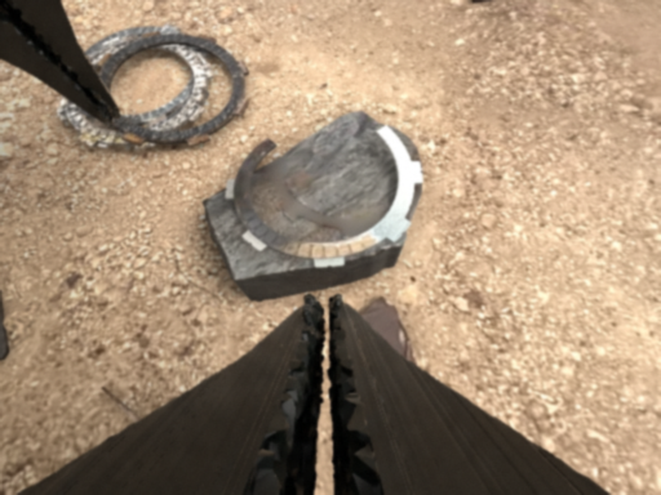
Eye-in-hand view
How much distance separates the camera from the mottled grey clutch plate at [145, 119]? Give it in m.
=> 0.259
Range to the grey flat stone block at [302, 190]? Give it in m.
=> 0.201
Determine the additional camera distance of the surface at [577, 141] over the broken clutch plate at [332, 252]. Give it in m.
=> 0.067
So which is further, the surface at [509, 477] or the surface at [252, 165]?
=> surface at [252, 165]
